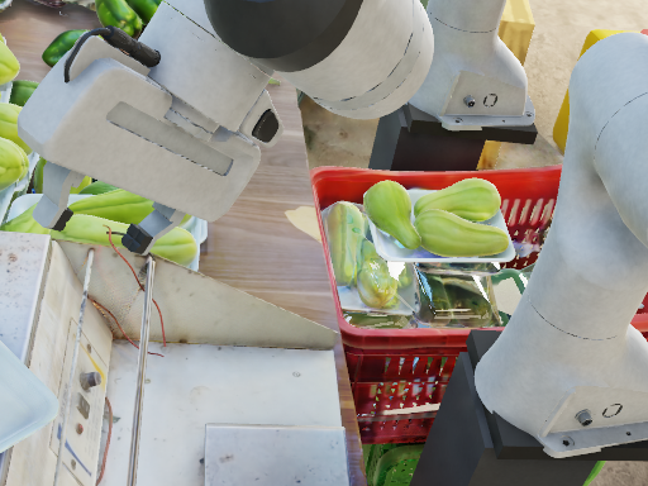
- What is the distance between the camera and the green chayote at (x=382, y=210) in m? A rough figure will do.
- 1.3 meters
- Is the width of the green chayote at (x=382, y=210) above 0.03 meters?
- Yes
